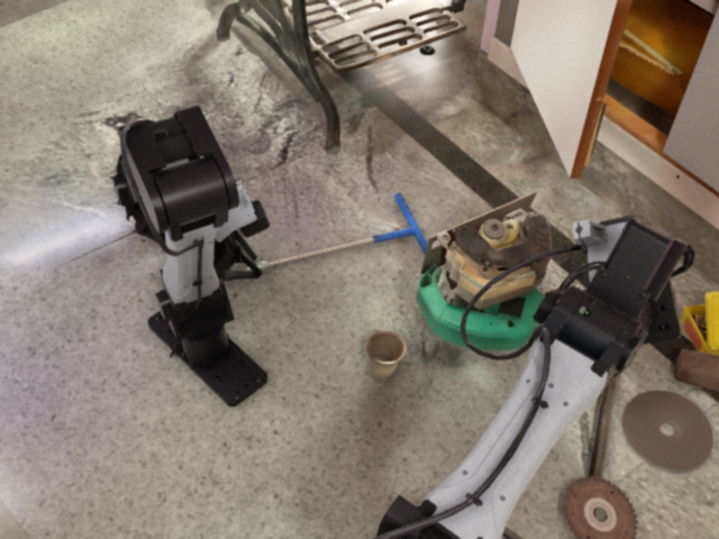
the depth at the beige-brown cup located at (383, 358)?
approx. 1227 millimetres
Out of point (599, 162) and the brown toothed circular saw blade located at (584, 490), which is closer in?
the brown toothed circular saw blade located at (584, 490)
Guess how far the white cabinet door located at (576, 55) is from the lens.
approx. 1168 millimetres
